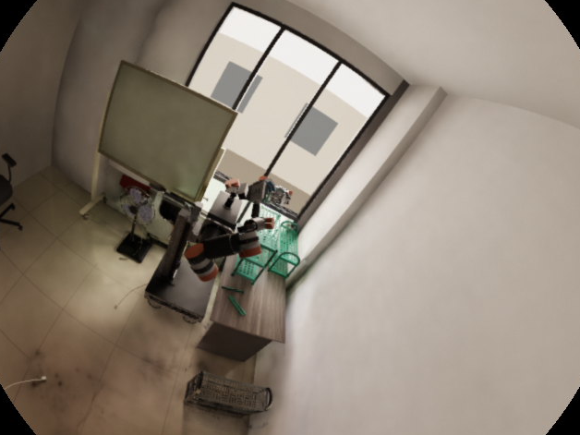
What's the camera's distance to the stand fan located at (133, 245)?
7 feet
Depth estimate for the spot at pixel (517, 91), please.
2 feet
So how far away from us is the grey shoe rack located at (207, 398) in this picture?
4 feet
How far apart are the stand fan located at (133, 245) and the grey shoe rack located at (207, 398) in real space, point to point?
6 feet
